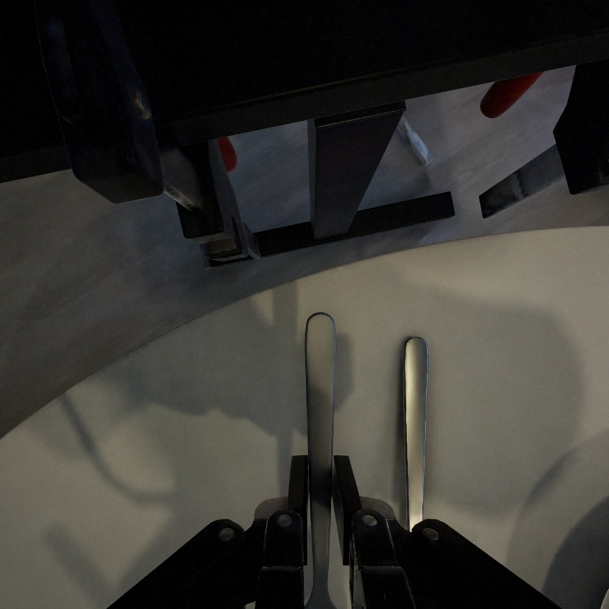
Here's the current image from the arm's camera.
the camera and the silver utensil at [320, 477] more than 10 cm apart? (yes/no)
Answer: yes
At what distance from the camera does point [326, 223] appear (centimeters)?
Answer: 70.1 cm
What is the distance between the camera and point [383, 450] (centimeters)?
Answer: 19.6 cm
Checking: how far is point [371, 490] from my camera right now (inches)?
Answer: 7.7 in
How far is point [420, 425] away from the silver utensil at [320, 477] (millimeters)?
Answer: 66 mm
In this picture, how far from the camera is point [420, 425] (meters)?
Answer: 0.188 m
